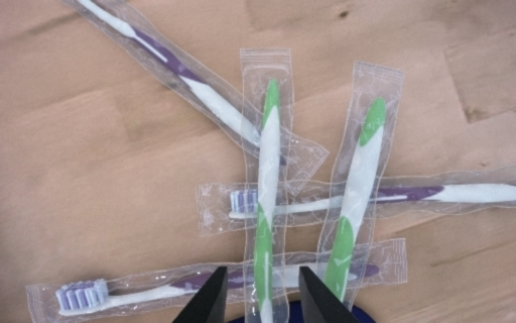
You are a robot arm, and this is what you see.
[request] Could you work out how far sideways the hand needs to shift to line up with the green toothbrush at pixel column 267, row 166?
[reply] 0.1 inches to the right
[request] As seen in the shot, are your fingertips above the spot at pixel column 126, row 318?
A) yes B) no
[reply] A
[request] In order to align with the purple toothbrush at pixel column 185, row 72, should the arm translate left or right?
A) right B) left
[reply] B
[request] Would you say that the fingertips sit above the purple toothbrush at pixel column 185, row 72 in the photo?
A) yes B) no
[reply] B
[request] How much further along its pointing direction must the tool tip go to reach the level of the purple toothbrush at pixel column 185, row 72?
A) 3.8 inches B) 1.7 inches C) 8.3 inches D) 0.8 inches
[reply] B
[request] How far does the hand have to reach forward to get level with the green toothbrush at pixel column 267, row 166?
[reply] 0.8 inches
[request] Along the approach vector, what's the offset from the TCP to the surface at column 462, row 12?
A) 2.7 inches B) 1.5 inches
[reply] A
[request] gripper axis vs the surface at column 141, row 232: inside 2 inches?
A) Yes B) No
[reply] B
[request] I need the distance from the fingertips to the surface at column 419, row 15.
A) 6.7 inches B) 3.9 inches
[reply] A
